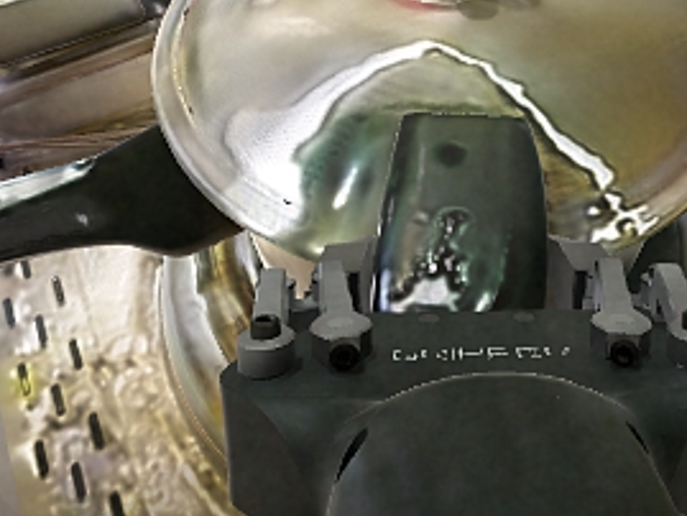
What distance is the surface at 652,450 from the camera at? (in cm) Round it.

about 10 cm

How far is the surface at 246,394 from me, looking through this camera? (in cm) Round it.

about 12 cm

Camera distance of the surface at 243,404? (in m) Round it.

about 0.12 m

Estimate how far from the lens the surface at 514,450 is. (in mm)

about 76 mm

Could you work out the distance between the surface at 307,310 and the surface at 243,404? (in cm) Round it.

about 5 cm

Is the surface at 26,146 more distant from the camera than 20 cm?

yes

